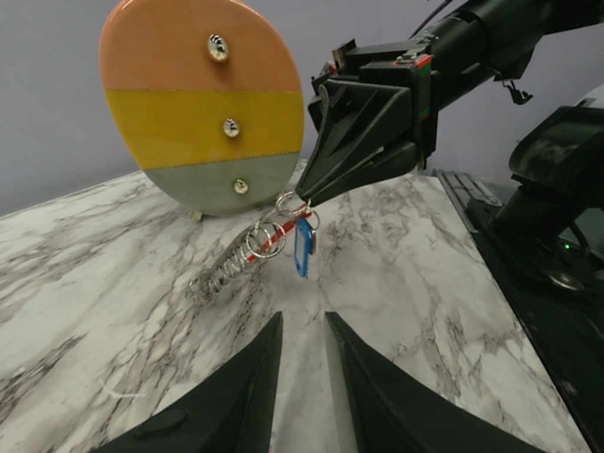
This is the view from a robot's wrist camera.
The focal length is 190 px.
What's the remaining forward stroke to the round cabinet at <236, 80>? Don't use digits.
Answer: Two hundred twenty-two millimetres.
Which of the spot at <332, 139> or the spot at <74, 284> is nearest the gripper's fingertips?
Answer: The spot at <332, 139>.
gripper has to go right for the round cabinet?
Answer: No.
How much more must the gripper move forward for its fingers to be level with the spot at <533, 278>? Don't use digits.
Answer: Seventy-seven millimetres.
